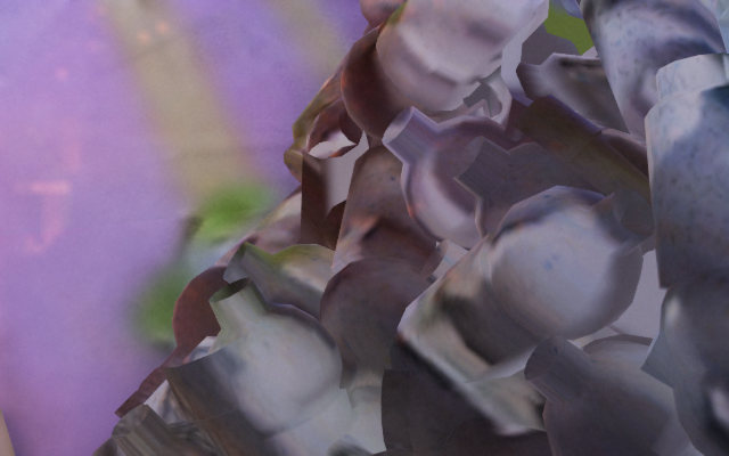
Find the distance between the spot at (x=669, y=136) and the spot at (x=570, y=173). Give it in inches.
1.8
Find the distance between the spot at (x=346, y=177) and the spot at (x=202, y=397). Give it in inches.
3.6
Find the distance between the spot at (x=347, y=385) and the spot at (x=622, y=414). Give it in inches.
3.7
the camera and the spot at (x=346, y=177) less than 45 inches apart?
Yes
between the spot at (x=294, y=316) and the spot at (x=622, y=414) which is further from camera
spot at (x=294, y=316)
I'd like the distance from the camera to the spot at (x=570, y=173). Give it in inches.
17.0
Checking: how far is the spot at (x=347, y=385) from my camera right now? Give it in inches.
18.3
